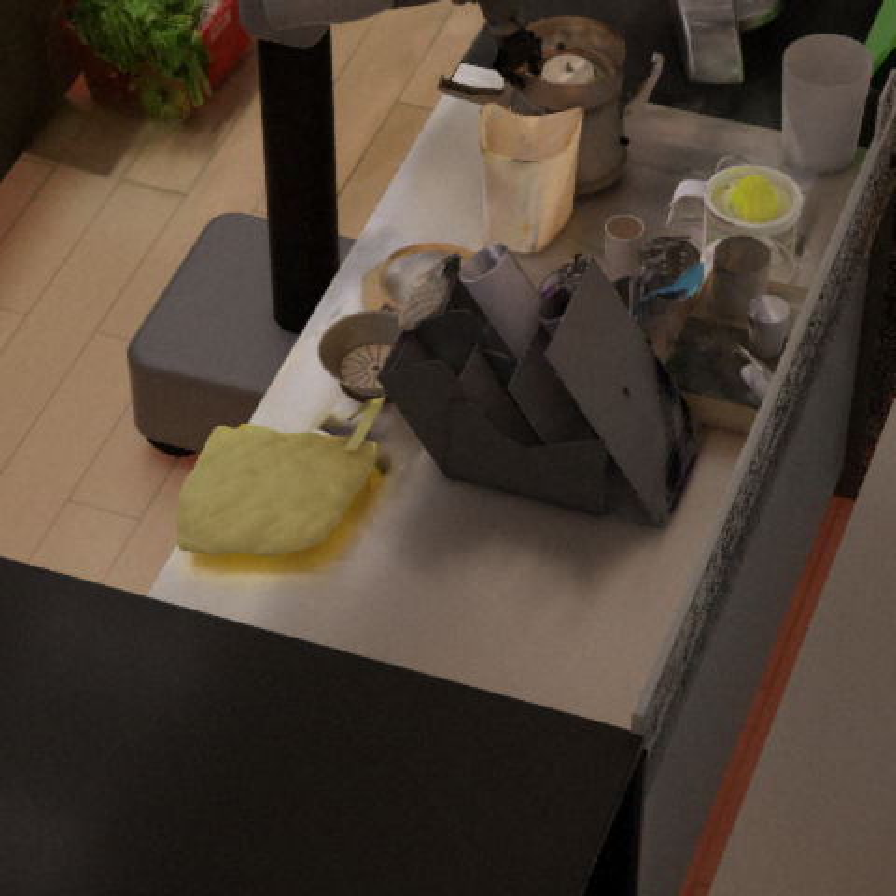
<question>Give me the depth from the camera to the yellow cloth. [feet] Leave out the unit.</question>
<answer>14.4</answer>
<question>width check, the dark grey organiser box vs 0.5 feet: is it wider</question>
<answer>Yes</answer>
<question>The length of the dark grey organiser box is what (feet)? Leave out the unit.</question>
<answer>1.5</answer>
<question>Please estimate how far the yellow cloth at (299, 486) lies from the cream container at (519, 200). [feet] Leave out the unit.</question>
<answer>2.3</answer>
